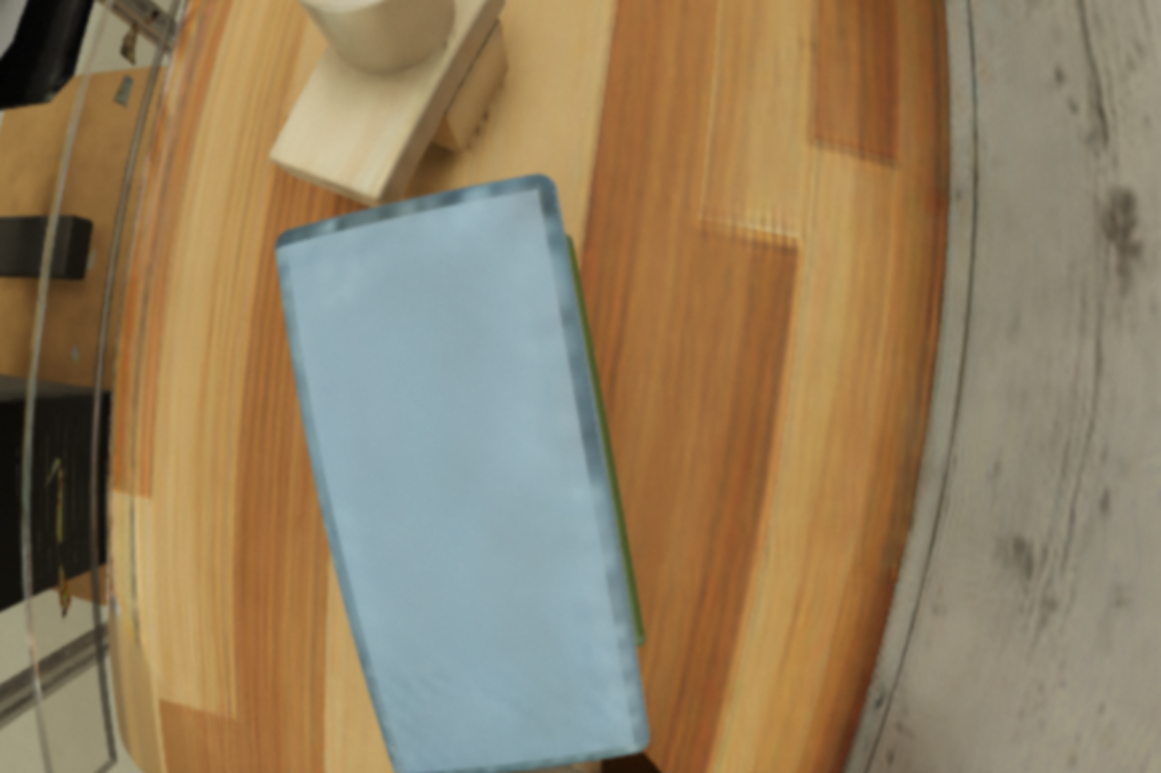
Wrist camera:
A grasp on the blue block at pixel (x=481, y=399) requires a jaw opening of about 28 millimetres.
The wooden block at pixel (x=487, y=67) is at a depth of 151 millimetres.
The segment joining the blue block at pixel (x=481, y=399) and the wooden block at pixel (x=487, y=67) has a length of 126 millimetres.
